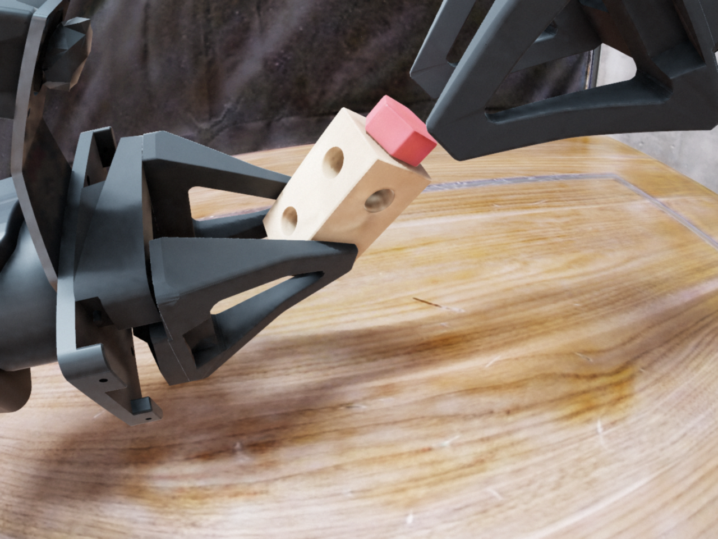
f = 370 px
**Question:** The red screw at (x=404, y=129) — depth, in millimeters? Answer in JSON.
**Answer:** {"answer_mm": 111}

**Question:** I need to know which of the surface at (x=228, y=337) and the surface at (x=141, y=250) is farther from the camera. Answer in JSON.
**Answer:** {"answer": "surface at (x=228, y=337)"}

**Question:** Checking: how far is the surface at (x=161, y=396) from my camera right now, in millimeters? Answer in JSON.
**Answer:** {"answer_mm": 197}

**Question:** What's the depth to the surface at (x=654, y=374), in millimeters? Answer in JSON.
**Answer:** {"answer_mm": 180}

**Question:** In this image, is the surface at (x=339, y=255) over 56 millimeters away from the camera? Answer in JSON.
**Answer:** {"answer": true}

**Question:** Give me the range from the camera to the surface at (x=363, y=458). Give it in millimeters. Answer in JSON.
**Answer:** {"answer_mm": 164}

**Question:** Tell me the distance from the viewpoint to the surface at (x=527, y=429). Give it in millimeters. Answer in JSON.
**Answer:** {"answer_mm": 167}

**Question:** Length of the straight line joining the red screw at (x=404, y=129) and the surface at (x=141, y=250), in millimeters? Answer in JSON.
**Answer:** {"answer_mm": 85}

